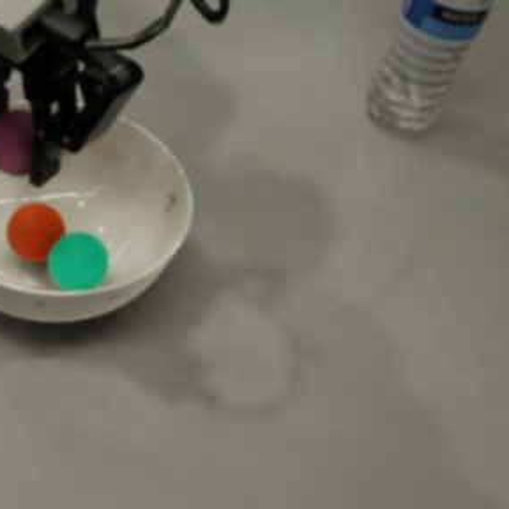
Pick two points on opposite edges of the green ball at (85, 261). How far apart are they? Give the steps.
Actual size ≈ 3.9 cm
Opposite edges: (48, 261), (109, 261)
Apparent size = 109 − 48 = 61 px
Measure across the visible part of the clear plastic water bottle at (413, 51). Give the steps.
Actual size ≈ 5.8 cm
Opposite edges: (390, 40), (455, 72)
Apparent size = √((455 − 390)² + (72 − 40)²) = 72 px
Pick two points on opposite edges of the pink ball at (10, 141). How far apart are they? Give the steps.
Actual size ≈ 3.8 cm
Opposite edges: (10, 109), (10, 174)
Apparent size = 174 − 109 = 65 px
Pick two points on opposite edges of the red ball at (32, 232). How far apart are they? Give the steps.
Actual size ≈ 3.9 cm
Opposite edges: (17, 254), (51, 206)
Apparent size = √((51 − 17)² + (254 − 206)²) = 59 px
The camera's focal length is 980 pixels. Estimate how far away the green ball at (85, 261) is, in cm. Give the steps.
Distance from the camera = focal length × actual size / apparent size = 980 × 3.9 / 61 = 62.7 cm
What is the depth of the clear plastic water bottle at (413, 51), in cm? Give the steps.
Distance from the camera = focal length × actual size / apparent size = 980 × 5.8 / 72 = 78.9 cm
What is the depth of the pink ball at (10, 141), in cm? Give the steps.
Distance from the camera = focal length × actual size / apparent size = 980 × 3.8 / 65 = 57.3 cm
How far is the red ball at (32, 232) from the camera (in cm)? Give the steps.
Distance from the camera = focal length × actual size / apparent size = 980 × 3.9 / 59 = 64.8 cm
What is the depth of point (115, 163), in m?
0.694
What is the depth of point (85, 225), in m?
0.696
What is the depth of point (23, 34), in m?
0.389
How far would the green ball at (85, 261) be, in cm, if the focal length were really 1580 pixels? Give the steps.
Distance from the camera = focal length × actual size / apparent size = 1580 × 3.9 / 61 = 101.0 cm
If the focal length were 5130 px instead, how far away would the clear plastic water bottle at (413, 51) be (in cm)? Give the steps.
Distance from the camera = focal length × actual size / apparent size = 5130 × 5.8 / 72 = 413.2 cm
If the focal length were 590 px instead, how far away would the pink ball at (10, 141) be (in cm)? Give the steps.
Distance from the camera = focal length × actual size / apparent size = 590 × 3.8 / 65 = 34.5 cm
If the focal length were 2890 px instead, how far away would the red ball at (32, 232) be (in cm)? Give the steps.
Distance from the camera = focal length × actual size / apparent size = 2890 × 3.9 / 59 = 191.0 cm
